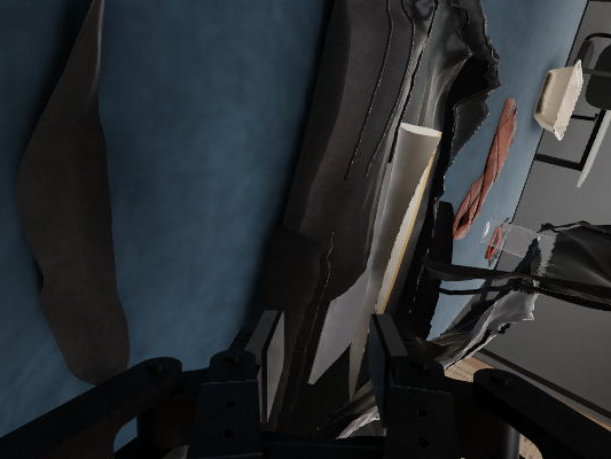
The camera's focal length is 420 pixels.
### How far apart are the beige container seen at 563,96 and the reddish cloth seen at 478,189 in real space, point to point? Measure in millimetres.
284mm

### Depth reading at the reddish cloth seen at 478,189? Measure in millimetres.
Around 640mm.

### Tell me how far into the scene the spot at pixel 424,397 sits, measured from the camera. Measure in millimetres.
Maybe 85mm.

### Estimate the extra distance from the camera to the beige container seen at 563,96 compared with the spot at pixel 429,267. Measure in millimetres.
About 535mm further away.

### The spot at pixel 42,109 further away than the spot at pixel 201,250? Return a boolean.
False

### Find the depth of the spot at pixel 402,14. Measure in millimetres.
Maybe 233mm.

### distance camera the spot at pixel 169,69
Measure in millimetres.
It's 169mm away.

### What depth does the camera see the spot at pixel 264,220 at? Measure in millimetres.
252mm.

